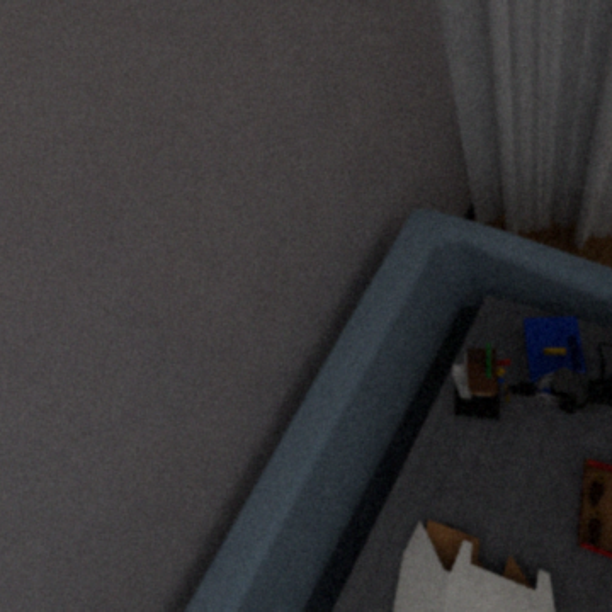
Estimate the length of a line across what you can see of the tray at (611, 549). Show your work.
Real size ≈ 17.5 cm
Edges: (599, 553), (606, 464)
Size in the image = √((606 - 599)² + (553 - 464)²) = 89 px
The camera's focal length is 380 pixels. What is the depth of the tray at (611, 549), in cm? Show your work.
Depth = focal length × real size / size in the image = 380 × 17.5 / 89 = 74.7 cm
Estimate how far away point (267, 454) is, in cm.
118.2
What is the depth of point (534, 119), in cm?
120.0
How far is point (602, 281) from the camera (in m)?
0.92
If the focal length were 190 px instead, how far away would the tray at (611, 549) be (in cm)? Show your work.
Depth = focal length × real size / size in the image = 190 × 17.5 / 89 = 37.4 cm
